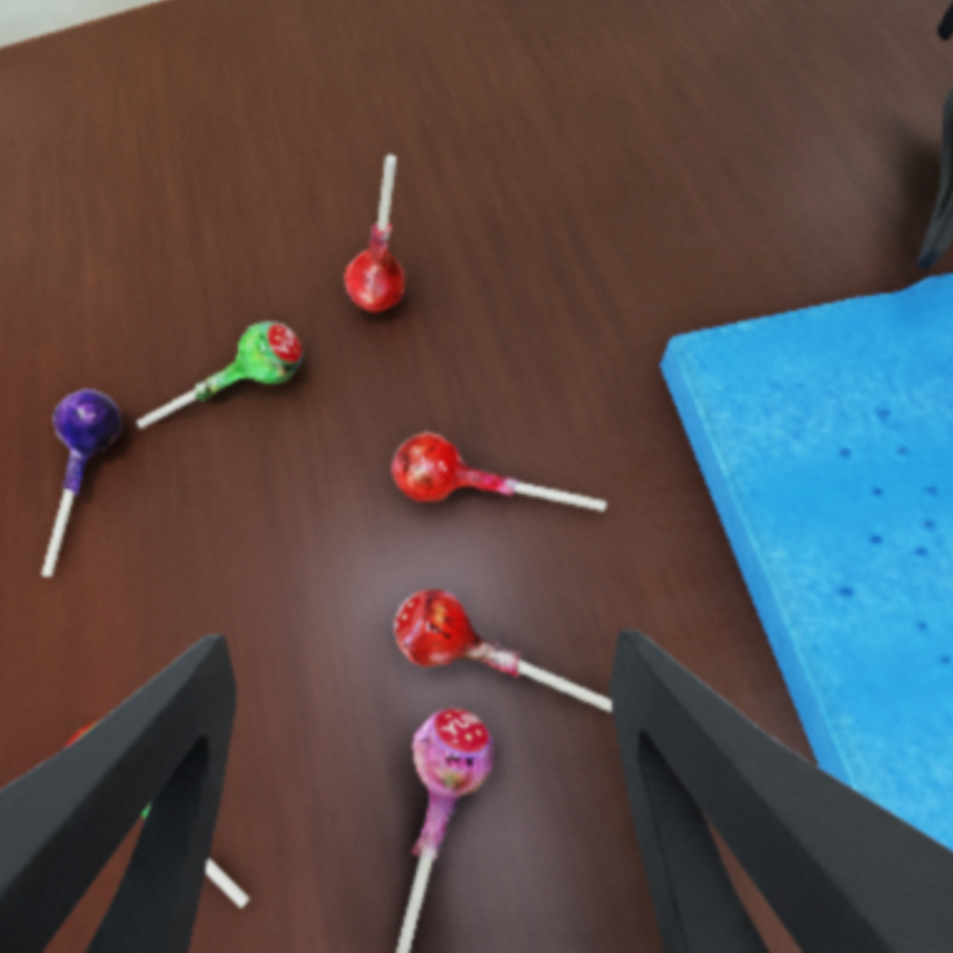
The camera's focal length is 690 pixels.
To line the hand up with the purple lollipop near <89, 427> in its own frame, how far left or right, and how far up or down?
Left by 13.6 centimeters, then down by 4.3 centimeters
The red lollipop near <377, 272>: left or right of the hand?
Left
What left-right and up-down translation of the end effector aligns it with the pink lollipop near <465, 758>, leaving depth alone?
Right by 1.4 centimeters, then down by 9.8 centimeters
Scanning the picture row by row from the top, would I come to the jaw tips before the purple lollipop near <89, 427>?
No
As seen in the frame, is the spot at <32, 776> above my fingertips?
No
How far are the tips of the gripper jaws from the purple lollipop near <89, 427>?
~22.2 centimeters
